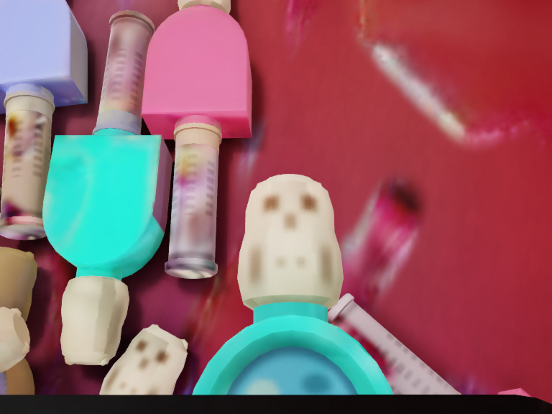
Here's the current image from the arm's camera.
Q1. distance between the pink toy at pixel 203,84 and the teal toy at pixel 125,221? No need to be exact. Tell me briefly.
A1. Best guess: 0.07 m.

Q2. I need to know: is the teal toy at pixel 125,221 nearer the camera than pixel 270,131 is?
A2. yes

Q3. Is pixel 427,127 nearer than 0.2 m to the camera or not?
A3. no

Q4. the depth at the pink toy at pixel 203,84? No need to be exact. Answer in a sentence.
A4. I'd say 0.27 m.

